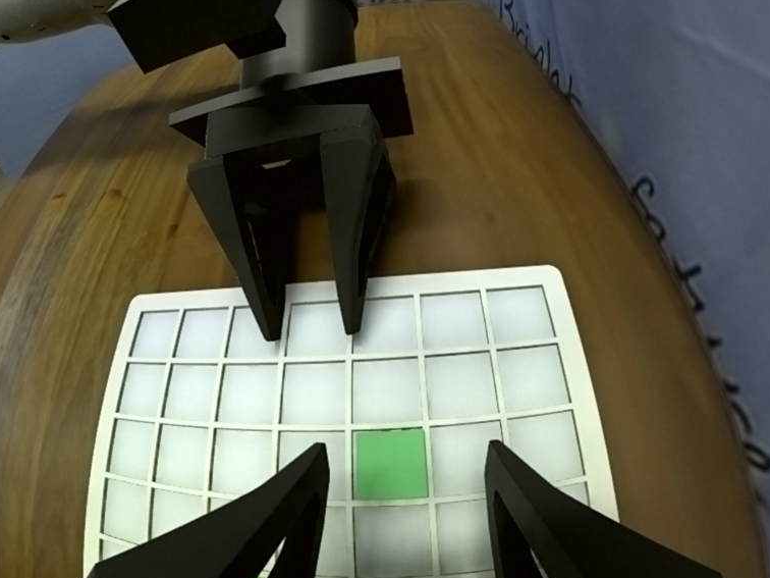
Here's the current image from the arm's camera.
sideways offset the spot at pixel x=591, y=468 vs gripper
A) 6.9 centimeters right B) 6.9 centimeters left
A
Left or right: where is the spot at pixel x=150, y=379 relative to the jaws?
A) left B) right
A
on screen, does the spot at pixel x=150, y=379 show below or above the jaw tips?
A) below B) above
B
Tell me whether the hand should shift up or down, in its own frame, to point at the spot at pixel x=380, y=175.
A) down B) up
B
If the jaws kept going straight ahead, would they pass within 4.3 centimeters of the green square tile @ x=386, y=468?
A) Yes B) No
A
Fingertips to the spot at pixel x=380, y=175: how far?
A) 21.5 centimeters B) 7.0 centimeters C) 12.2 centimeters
C
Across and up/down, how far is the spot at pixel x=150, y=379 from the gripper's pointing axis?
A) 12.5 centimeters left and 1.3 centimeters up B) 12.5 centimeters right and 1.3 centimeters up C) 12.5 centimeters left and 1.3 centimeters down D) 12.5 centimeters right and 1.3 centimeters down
C
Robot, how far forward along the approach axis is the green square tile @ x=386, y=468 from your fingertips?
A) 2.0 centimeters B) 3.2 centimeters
A
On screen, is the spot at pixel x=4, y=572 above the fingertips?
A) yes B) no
B
